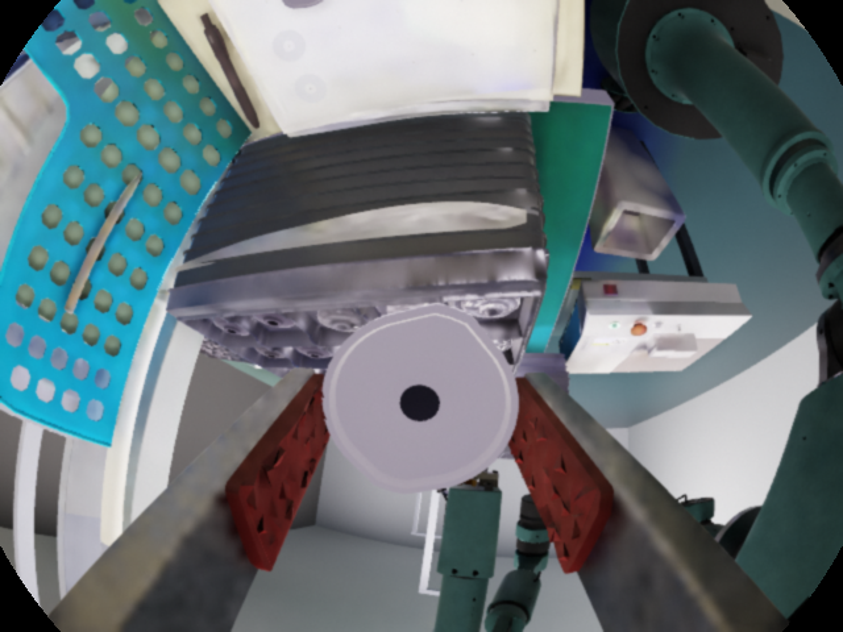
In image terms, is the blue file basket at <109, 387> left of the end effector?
Yes.
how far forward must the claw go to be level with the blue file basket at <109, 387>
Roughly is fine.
0.07 m.
